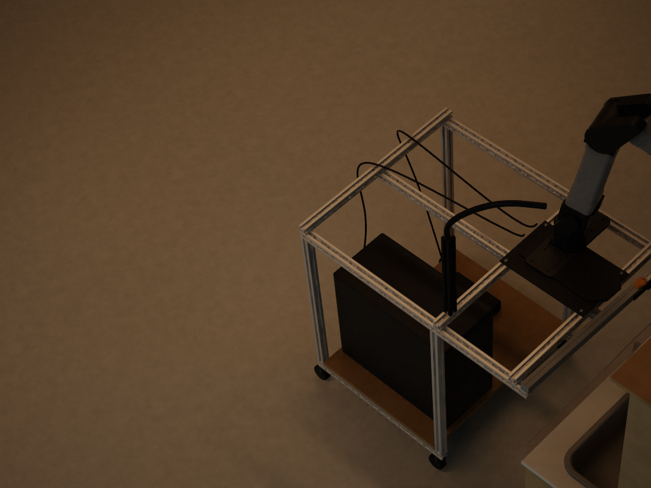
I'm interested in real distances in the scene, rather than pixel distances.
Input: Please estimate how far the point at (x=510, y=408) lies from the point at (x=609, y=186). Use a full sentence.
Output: A straight line from the point at (x=510, y=408) to the point at (x=609, y=186) would be 0.74 m long.
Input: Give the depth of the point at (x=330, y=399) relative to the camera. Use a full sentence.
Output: The distance from the camera to the point at (x=330, y=399) is 3.58 m.
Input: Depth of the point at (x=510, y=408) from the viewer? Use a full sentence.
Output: The point at (x=510, y=408) sits 3.52 m from the camera.
